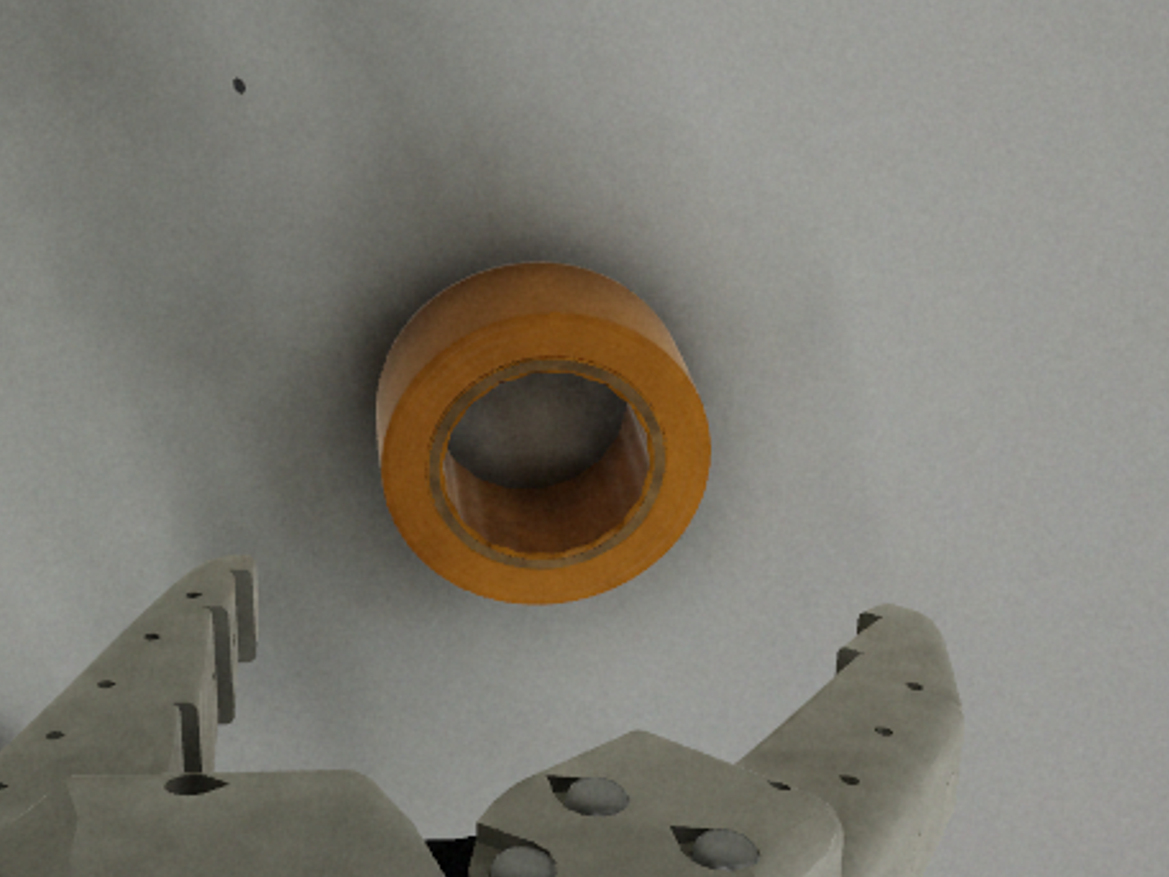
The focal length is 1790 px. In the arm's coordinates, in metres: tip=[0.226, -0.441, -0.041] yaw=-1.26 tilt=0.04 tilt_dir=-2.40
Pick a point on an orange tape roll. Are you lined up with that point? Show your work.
Orange tape roll: at (587, 535)
Spot straight below the gripper: (365, 416)
Offset right in the image ≈ 0.028 m
Offset up in the image ≈ -0.010 m
Image right, in the arm's axes = (cos(yaw), sin(yaw)) = (cos(-1.26), sin(-1.26)) = (0.306, -0.952)
Image up, in the arm's axes = (-sin(yaw), cos(yaw)) = (0.952, 0.306)
Move = offset right × image right + offset up × image up = 0.028 × (0.306, -0.952) + (-0.010) × (0.952, 0.306) = (-0.001, -0.030) m
Goal = tip + move = (0.226, -0.441) + (-0.001, -0.030) = (0.225, -0.471) m
Length of the move = √((-0.001)² + (-0.030)²) = 0.030 m
Lined up (within 0.02 m)? 0.030 ≥ 0.02, so no
